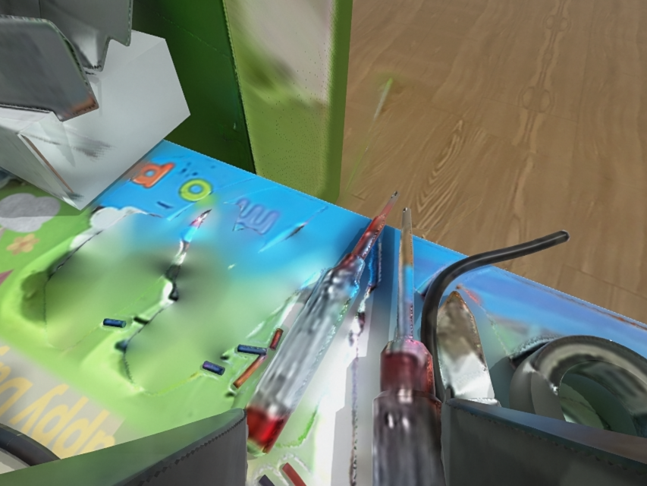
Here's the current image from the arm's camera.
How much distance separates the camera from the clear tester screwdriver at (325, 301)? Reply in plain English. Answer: The camera is 138 millimetres from the clear tester screwdriver at (325, 301).
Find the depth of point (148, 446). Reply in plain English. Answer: Close to 36 millimetres.
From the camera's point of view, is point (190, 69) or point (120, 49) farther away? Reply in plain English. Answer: Point (190, 69), it's more distant.
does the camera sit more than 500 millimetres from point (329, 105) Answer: No.
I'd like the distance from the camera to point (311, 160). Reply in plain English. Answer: I'd estimate 394 millimetres.
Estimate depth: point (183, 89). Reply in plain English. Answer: The camera is 252 millimetres from point (183, 89).
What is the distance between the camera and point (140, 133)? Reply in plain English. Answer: 198 millimetres or so.
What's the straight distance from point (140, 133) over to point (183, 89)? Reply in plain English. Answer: 72 millimetres
